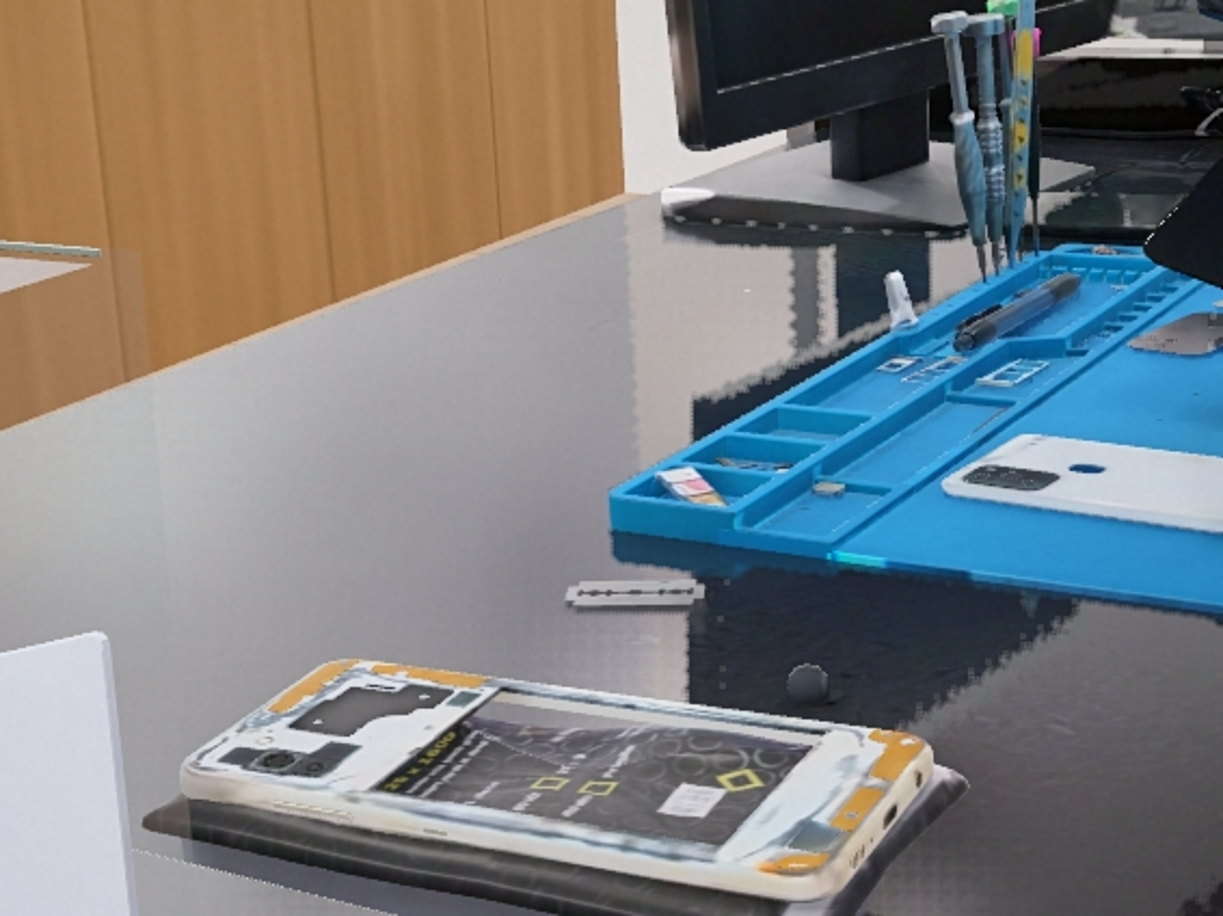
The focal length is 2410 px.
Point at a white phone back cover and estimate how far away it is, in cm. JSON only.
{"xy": [1163, 480], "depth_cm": 80.4}
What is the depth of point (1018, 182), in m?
1.090
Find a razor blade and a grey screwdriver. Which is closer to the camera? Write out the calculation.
Razor blade: at (677, 582), depth ≈ 75.4 cm
Grey screwdriver: at (971, 152), depth ≈ 106.2 cm
Comparison: 75.4 < 106.2
Closer to the camera: razor blade
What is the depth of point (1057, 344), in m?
0.979
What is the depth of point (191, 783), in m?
0.556
